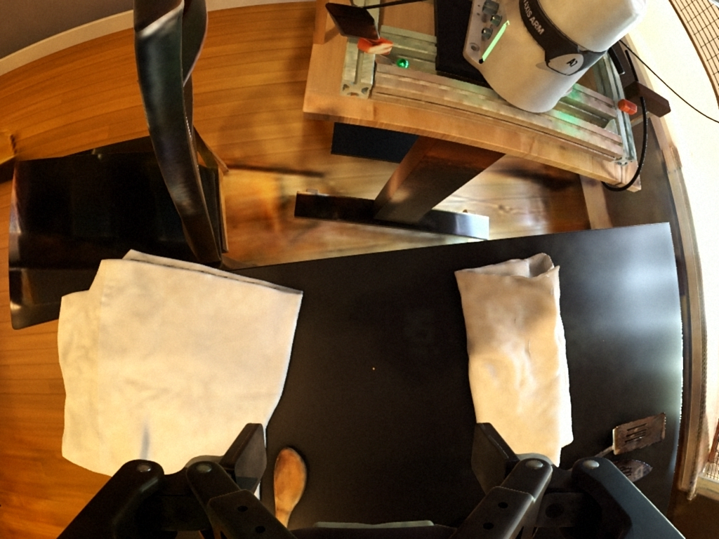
Now find how far the folded white towel at 518,408 is from point 222,97. Answer: 1303 millimetres
So how far away from us is the metal spatula at 618,434 in this picture? Answer: 459 millimetres
Depth estimate for the folded white towel at 518,408, please. Answer: 379 millimetres
Taking point 182,180 as the reference, how far behind it is point 420,359 in depth? Answer: 127 millimetres
